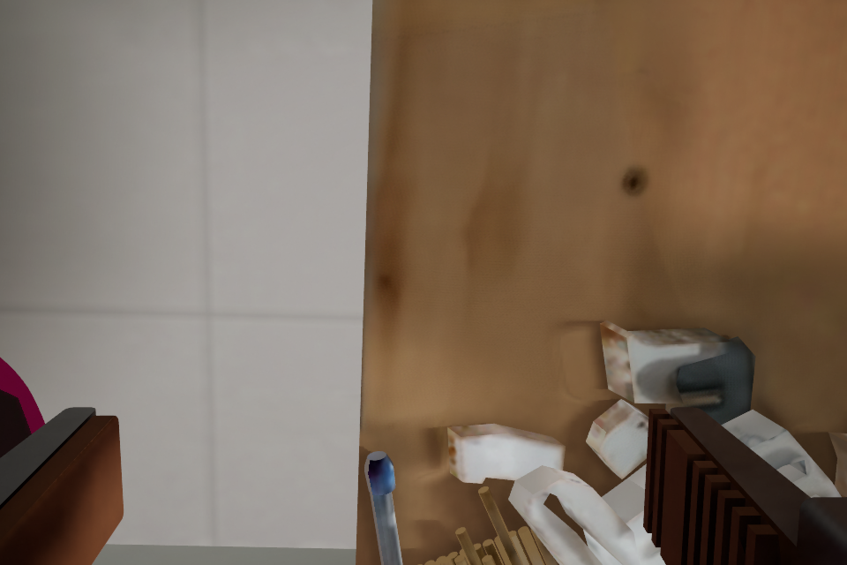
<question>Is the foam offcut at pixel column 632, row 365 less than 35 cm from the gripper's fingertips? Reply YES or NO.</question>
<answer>YES</answer>
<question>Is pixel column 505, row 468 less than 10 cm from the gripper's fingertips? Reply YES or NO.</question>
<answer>NO</answer>
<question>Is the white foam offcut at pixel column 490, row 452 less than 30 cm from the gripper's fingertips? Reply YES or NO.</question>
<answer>YES</answer>
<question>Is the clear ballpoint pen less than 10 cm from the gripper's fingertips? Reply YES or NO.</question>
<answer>NO</answer>
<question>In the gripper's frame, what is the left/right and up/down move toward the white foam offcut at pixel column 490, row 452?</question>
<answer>right: 3.6 cm, down: 7.4 cm</answer>
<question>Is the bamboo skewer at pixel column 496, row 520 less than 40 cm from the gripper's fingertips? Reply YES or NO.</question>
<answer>YES</answer>
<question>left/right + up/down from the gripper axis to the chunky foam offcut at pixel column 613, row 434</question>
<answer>right: 7.9 cm, down: 6.8 cm</answer>
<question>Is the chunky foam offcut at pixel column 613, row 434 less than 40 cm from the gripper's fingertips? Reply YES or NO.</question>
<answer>YES</answer>
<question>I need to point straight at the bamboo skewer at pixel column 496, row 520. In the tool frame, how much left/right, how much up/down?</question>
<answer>right: 3.8 cm, down: 10.1 cm</answer>
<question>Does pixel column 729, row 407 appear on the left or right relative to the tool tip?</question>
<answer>right</answer>
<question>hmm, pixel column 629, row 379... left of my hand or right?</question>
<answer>right</answer>
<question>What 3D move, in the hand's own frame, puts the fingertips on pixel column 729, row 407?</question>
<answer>right: 12.1 cm, down: 5.9 cm, forward: 20.5 cm</answer>
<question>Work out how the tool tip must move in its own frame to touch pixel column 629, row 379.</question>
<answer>right: 8.2 cm, down: 4.6 cm, forward: 19.7 cm</answer>
